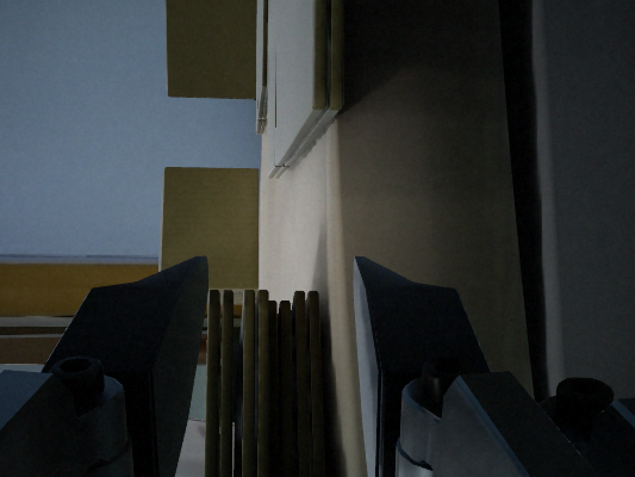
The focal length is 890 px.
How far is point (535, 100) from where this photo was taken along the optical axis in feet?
0.778

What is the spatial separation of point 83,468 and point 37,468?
1.1 cm

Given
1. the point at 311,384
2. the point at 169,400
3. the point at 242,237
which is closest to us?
the point at 169,400

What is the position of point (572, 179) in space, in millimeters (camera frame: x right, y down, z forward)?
(66, -15, 231)

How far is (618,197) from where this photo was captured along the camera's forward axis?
0.758 ft

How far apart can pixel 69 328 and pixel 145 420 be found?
0.017 meters

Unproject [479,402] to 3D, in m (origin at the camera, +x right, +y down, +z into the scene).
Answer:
(0.014, 0.014, 0.075)

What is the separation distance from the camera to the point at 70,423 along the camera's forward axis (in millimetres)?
82

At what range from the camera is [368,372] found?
11.4 cm

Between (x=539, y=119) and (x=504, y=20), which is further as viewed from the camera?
(x=504, y=20)

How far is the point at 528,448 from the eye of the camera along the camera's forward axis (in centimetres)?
6.8

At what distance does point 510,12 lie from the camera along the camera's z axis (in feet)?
0.852

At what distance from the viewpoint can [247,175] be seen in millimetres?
930

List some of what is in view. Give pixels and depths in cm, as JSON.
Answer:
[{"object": "flat cardboard blank", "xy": [307, 91], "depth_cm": 21.1}]

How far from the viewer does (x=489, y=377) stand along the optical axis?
7.9 centimetres

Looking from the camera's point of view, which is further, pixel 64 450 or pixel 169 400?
pixel 169 400

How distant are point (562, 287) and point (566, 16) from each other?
2.89 inches

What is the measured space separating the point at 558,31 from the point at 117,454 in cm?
18.6
